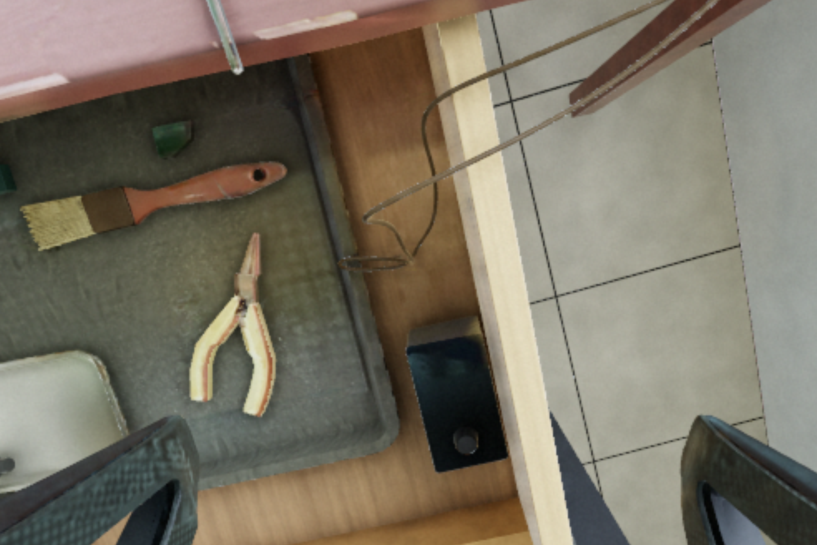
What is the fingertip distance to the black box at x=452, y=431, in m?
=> 0.240 m
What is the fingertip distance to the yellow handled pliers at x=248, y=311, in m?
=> 0.294 m
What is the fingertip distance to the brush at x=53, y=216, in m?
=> 0.365 m
